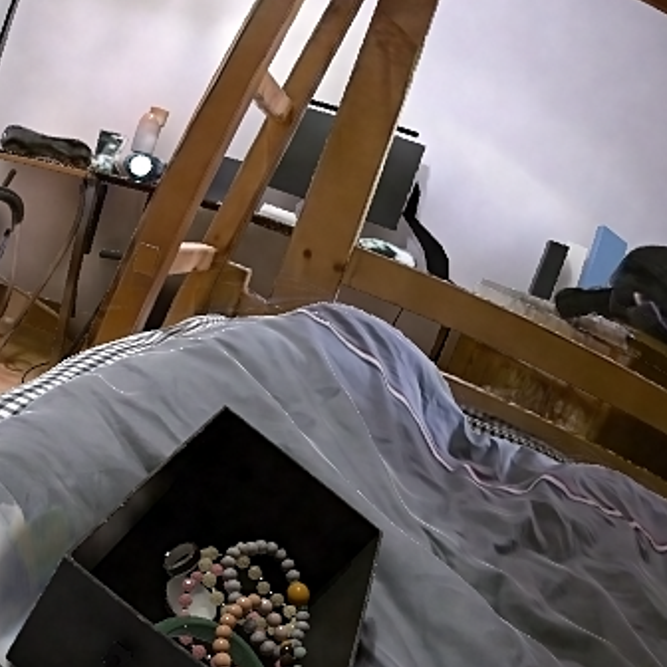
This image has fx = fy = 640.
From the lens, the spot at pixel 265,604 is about 302 millimetres away.
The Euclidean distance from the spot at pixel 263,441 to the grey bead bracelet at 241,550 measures 65 millimetres.
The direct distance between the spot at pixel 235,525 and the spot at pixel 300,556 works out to 45 millimetres.
